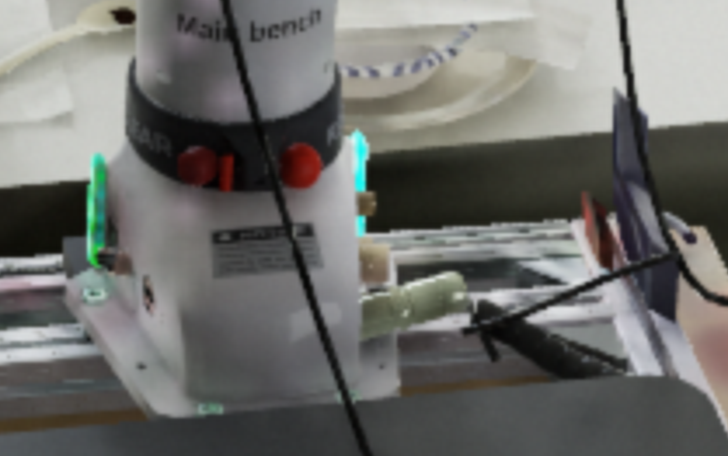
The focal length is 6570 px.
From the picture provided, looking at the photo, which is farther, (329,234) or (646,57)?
(646,57)

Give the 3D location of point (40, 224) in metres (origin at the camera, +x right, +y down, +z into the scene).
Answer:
(-0.194, -0.002, 3.939)

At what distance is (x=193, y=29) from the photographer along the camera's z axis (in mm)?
3578

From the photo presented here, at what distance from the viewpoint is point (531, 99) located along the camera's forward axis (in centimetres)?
402.2

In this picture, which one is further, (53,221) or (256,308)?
(53,221)

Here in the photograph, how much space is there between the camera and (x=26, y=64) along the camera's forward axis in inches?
158.91

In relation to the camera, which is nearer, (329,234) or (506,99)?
(329,234)

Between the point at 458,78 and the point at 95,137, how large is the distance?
0.232 meters

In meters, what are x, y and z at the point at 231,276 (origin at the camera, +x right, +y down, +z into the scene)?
(-0.072, 0.027, 3.592)

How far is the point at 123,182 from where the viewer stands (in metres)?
3.653

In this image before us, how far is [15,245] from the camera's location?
3.943m

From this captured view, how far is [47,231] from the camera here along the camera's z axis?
12.936 ft

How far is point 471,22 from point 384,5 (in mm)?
60

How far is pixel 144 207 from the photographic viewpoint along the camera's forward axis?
143.04 inches

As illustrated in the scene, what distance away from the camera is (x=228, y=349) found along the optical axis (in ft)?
11.783

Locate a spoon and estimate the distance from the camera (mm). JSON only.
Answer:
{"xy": [113, 12], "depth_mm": 4084}

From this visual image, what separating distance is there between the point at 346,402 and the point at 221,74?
0.229 meters

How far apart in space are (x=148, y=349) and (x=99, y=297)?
0.055m
